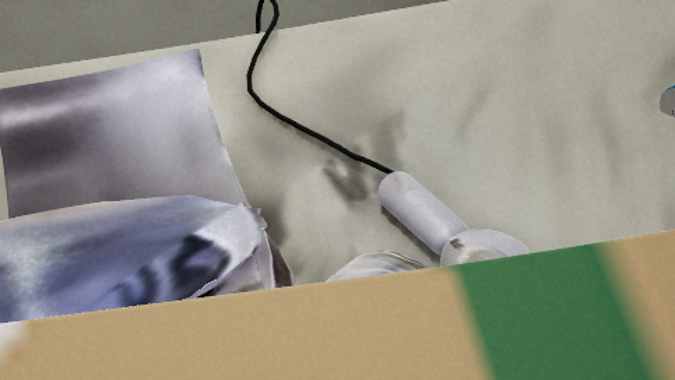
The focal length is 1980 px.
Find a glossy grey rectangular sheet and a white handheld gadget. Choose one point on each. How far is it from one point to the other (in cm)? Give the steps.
Glossy grey rectangular sheet: pixel (154, 111), depth ≈ 151.3 cm
White handheld gadget: pixel (440, 234), depth ≈ 145.9 cm
Difference in the image plane ≈ 23.3 cm
Depth difference = 151.3 − 145.9 = 5.4 cm
Straight-line distance = √(difference in the image plane² + depth difference²) = √(23.3² + 5.4²) = 23.9 cm
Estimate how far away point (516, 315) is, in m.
0.854
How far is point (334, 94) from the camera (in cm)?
158.1
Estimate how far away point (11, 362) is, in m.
0.844
